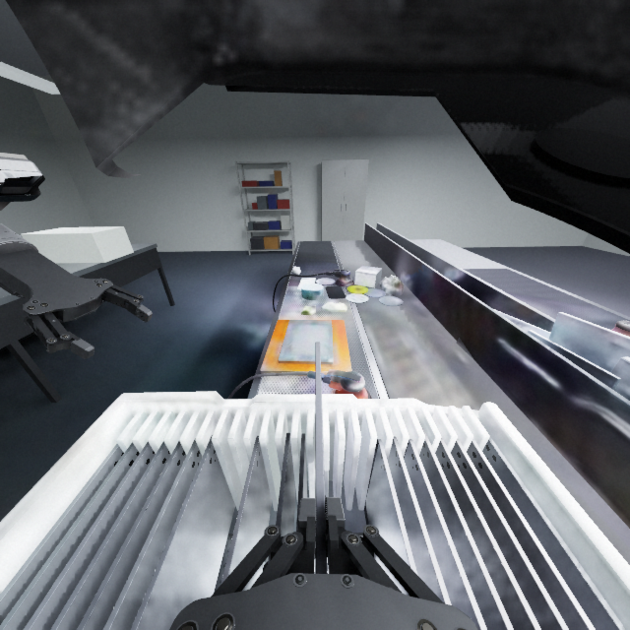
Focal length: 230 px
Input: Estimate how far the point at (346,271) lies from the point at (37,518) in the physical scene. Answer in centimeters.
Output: 136.9 cm.
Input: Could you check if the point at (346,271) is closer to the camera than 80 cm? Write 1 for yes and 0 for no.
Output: 0
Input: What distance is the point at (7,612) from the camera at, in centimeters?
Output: 21.4 cm.
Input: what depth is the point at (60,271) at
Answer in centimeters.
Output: 28.7 cm.
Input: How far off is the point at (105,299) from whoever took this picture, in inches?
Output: 12.4 in.
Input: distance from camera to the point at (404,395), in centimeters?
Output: 68.3 cm.
